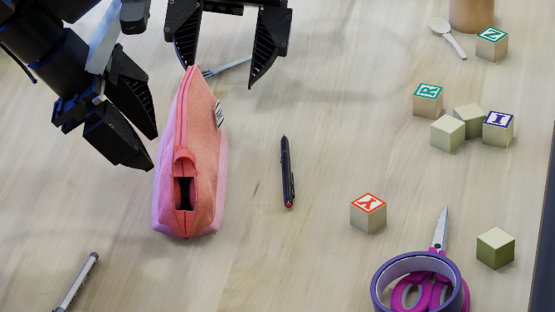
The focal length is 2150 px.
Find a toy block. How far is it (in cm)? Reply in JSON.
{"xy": [451, 134], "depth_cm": 241.7}
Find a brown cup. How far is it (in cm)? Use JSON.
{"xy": [467, 7], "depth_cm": 263.1}
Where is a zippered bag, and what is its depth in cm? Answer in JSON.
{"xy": [182, 186], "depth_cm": 233.1}
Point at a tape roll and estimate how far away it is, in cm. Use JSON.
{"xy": [427, 265], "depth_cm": 220.9}
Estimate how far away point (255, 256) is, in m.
2.277
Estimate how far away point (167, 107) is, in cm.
253.0
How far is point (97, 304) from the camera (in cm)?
221.7
